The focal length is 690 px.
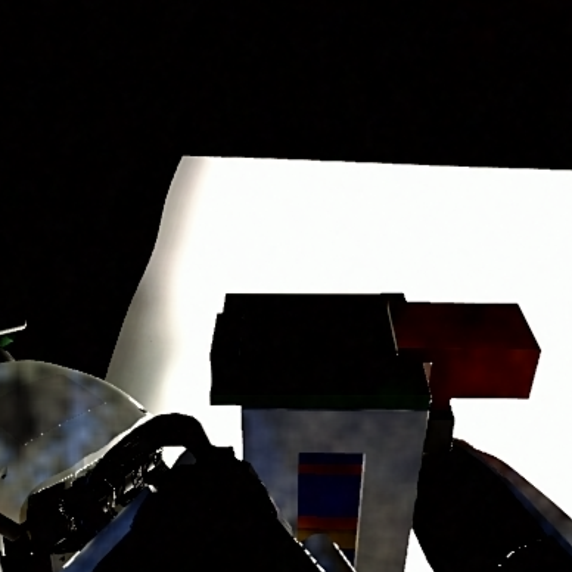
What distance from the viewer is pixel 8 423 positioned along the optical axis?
33.7 cm

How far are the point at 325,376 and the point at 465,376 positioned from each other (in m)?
0.030

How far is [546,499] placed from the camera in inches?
5.76

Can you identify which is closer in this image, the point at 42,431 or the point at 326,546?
the point at 326,546

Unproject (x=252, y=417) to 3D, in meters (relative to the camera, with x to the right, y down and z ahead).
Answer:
(-0.007, 0.027, 0.140)

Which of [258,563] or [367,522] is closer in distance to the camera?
[258,563]

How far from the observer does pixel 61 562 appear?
31.5 cm

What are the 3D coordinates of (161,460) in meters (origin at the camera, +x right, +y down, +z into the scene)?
(-0.066, 0.093, 0.371)

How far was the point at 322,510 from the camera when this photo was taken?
0.524 ft

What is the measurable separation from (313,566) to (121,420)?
11.72 inches

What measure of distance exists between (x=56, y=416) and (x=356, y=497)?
0.231 meters

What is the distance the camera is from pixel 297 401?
138 mm

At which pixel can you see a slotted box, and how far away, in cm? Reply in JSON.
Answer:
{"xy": [375, 360], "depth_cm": 14.6}

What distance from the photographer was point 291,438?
0.469ft

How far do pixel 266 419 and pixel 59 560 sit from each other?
0.222 metres

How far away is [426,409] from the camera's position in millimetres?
139

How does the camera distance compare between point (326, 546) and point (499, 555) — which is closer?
point (326, 546)

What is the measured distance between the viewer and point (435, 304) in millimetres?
157
